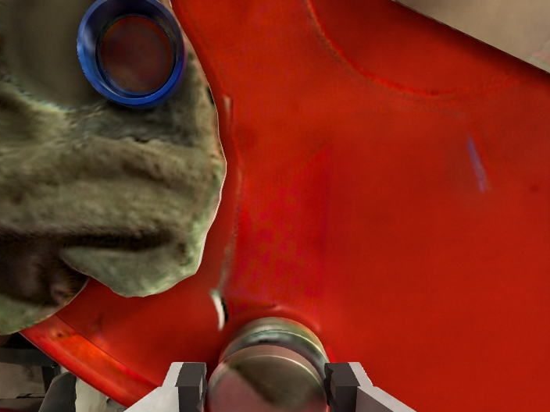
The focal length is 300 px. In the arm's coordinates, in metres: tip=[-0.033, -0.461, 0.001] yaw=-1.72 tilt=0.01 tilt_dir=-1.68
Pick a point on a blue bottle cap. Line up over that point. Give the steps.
Blue bottle cap: pixel (137, 44)
Spot straight below the gripper: (264, 364)
Offset right in the image ≈ -0.052 m
Offset up in the image ≈ 0.140 m
Image right, in the arm's axes = (cos(yaw), sin(yaw)) = (cos(-1.72), sin(-1.72)) = (-0.149, -0.989)
Image up, in the arm's axes = (-sin(yaw), cos(yaw)) = (0.989, -0.149)
Move = offset right * image right + offset up * image up = -0.052 * (-0.149, -0.989) + 0.140 * (0.989, -0.149) = (0.146, 0.031) m
Target = tip + move = (-0.033, -0.461) + (0.146, 0.031) = (0.113, -0.430) m
Length of the move = sqrt(0.146^2 + 0.031^2) = 0.149 m
Lined up before moving (within 0.02 m)? 0.149 >= 0.02, so no
